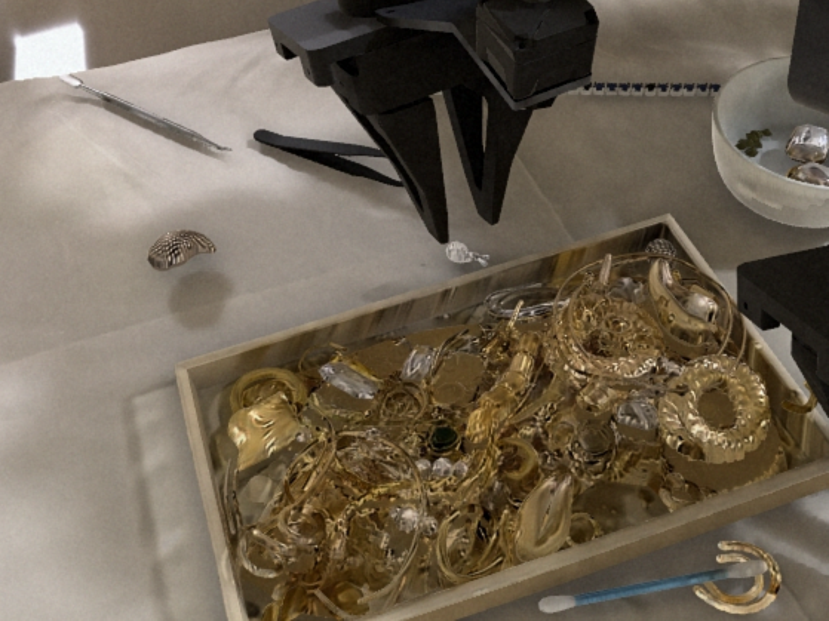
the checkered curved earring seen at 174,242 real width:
1.6 cm.
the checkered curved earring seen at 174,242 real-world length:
2.8 cm.
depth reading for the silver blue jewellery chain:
45.7 cm.
